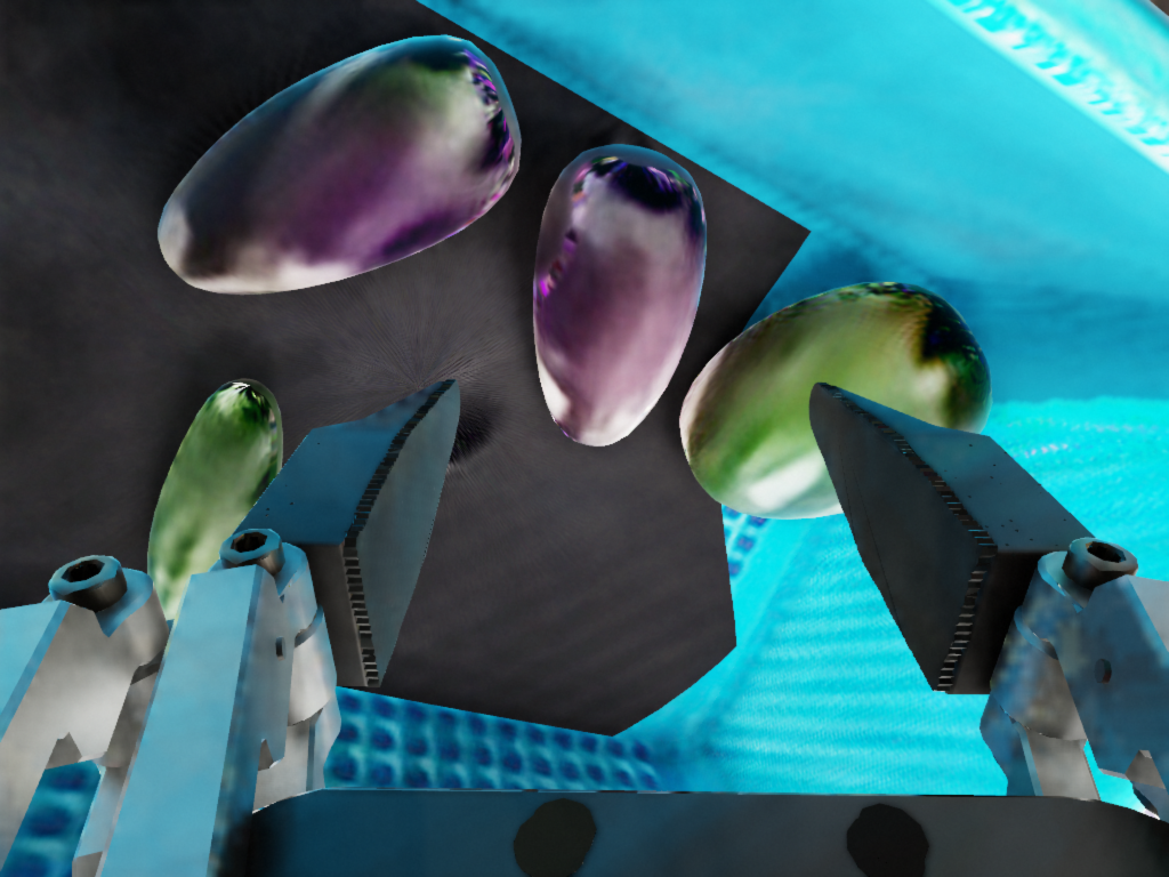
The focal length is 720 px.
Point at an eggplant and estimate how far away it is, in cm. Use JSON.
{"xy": [604, 332], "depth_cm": 16.8}
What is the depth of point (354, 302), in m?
0.187
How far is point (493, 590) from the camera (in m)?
0.228
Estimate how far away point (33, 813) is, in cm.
15.9
